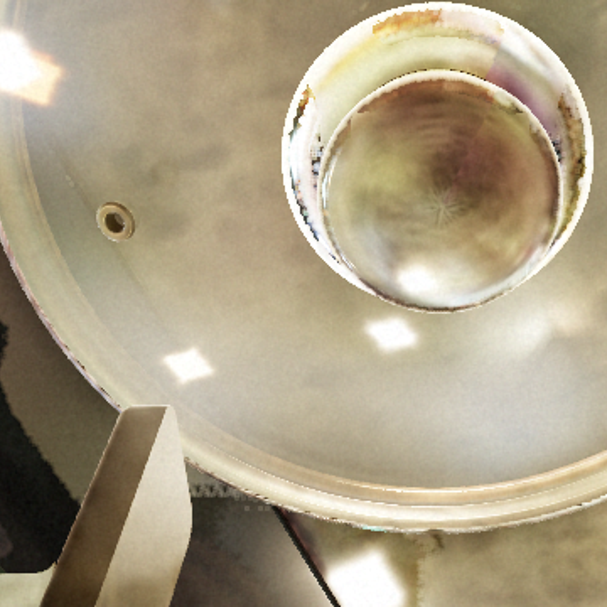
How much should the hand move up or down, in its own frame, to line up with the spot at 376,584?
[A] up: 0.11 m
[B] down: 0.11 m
[B]
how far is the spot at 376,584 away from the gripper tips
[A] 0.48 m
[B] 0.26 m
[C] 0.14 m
[C]
